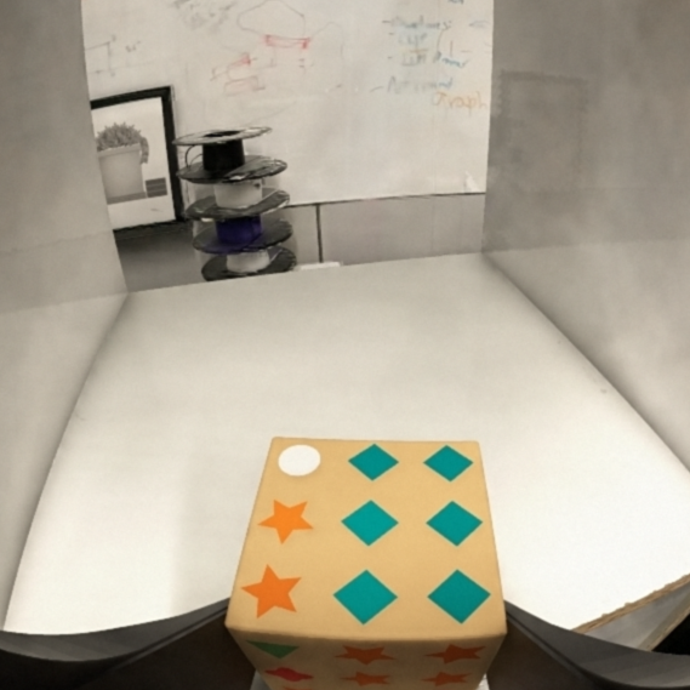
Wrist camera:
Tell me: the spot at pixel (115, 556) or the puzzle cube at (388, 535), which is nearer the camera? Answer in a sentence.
It looks like the puzzle cube at (388, 535) is nearer.
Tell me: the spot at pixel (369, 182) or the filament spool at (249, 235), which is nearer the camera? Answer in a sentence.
It looks like the filament spool at (249, 235) is nearer.
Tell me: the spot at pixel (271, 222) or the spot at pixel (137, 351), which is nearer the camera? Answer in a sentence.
It looks like the spot at pixel (137, 351) is nearer.
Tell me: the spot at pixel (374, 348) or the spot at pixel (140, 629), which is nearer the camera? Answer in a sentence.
It looks like the spot at pixel (140, 629) is nearer.
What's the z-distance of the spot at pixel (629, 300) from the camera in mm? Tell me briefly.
About 201 millimetres.
